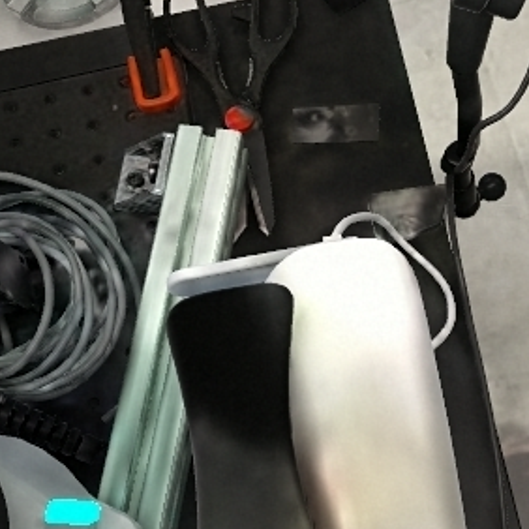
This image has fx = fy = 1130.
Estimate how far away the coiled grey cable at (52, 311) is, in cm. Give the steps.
True size ≈ 13.5 cm
Edge pixels: (19, 174), (71, 390)
Apparent size = √((71 - 19)² + (390 - 174)²) = 222 px
Depth = focal length × true size / apparent size = 1130 × 13.5 / 222 = 68.7 cm
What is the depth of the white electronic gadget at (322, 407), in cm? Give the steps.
True size ≈ 11.4 cm
Edge pixels: (185, 417), (444, 399)
Apparent size = √((444 - 185)² + (417 - 399)²) = 260 px
Depth = focal length × true size / apparent size = 1130 × 11.4 / 260 = 49.5 cm
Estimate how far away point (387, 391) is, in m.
0.48
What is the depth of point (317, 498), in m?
0.47
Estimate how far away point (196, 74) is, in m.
0.73
